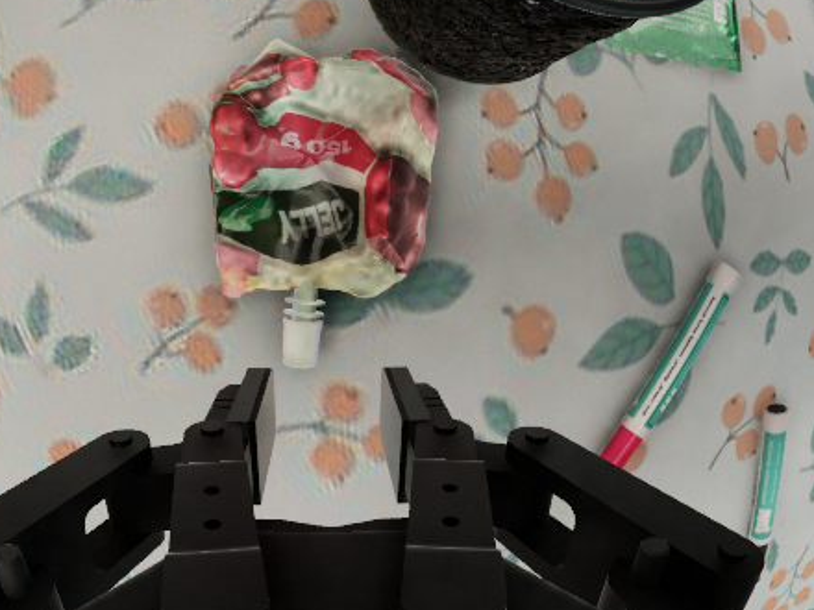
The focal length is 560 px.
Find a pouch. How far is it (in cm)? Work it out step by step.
Location: (330, 202)
Edges: (303, 321), (330, 57)
Apparent span = sqrt((330 - 303)**2 + (321 - 57)**2) = 265 px
Real span ~ 10.7 cm
Depth = focal length * real span / apparent span = 560 * 10.7 / 265 = 22.6 cm
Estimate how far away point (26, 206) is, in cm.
24.2
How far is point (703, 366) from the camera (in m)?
0.26
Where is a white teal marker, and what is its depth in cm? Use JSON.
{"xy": [774, 433], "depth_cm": 25.6}
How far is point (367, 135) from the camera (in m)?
0.21
